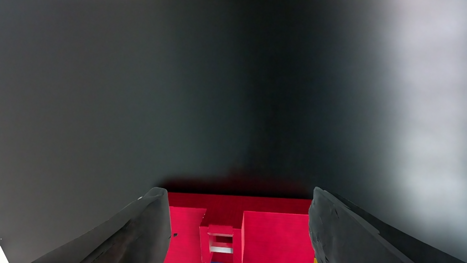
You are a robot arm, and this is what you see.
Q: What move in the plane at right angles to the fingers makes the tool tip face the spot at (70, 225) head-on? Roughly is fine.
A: Left by 21 cm and down by 14 cm
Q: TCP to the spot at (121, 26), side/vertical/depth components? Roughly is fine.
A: Left by 11 cm, up by 10 cm and forward by 15 cm
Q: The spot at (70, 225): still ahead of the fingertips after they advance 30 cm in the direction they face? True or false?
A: False
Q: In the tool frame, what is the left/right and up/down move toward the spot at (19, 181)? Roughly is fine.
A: Left by 27 cm and down by 8 cm
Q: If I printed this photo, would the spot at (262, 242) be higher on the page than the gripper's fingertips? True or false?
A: False
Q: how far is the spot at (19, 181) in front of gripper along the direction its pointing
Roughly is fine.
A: 17 cm
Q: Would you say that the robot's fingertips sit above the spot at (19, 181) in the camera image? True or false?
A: False
